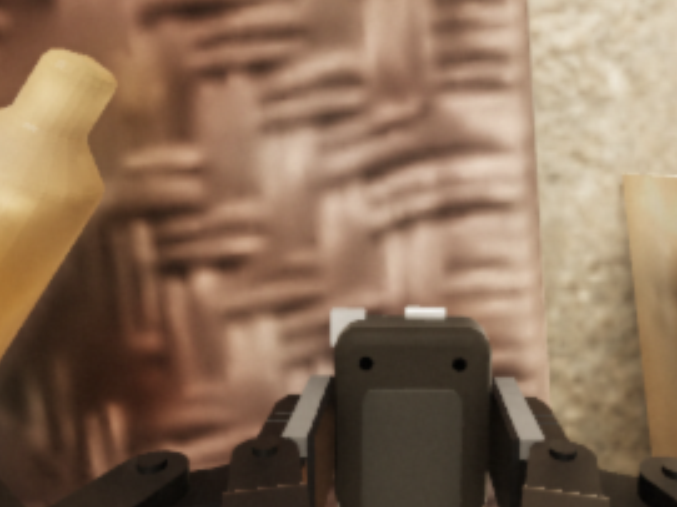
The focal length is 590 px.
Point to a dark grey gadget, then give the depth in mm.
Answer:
(418,488), 142 mm

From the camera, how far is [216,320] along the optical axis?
6.29 inches

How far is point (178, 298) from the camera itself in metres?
0.160

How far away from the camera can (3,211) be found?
12.6 centimetres

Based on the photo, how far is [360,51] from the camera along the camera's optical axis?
0.143 meters

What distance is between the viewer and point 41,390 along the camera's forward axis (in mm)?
169

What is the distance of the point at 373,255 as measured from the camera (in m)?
0.151

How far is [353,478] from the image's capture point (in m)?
0.144

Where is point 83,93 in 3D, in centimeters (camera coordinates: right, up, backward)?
(-5.2, 3.4, -13.1)

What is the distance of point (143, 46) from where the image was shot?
14.9 centimetres

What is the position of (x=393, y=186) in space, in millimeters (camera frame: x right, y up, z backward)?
(16, 18, -148)
